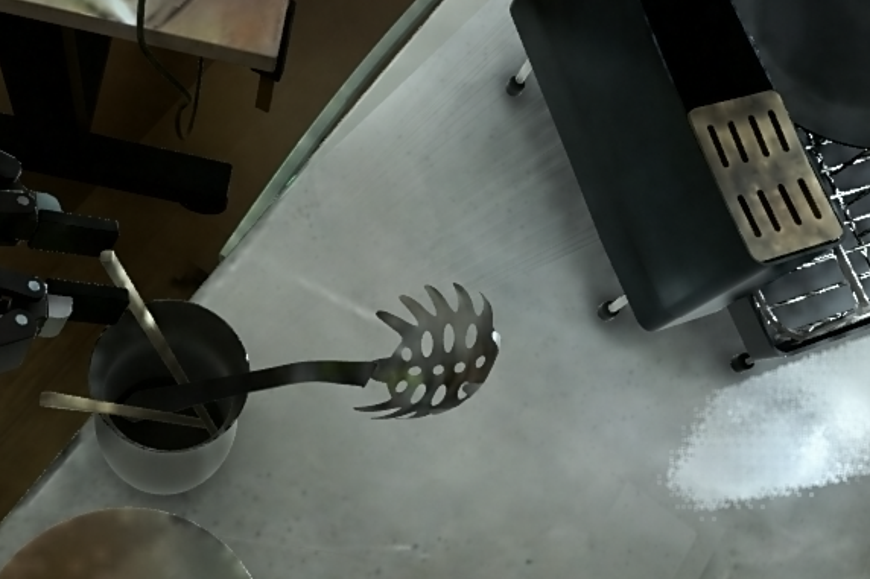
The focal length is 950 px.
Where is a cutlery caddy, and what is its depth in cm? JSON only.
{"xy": [613, 5], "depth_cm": 58.2}
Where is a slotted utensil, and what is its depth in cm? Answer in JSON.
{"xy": [303, 374], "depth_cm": 43.5}
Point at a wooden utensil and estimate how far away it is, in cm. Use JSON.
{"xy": [110, 263], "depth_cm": 43.5}
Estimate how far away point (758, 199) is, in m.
0.546
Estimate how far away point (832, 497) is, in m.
0.726
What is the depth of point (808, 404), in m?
0.742
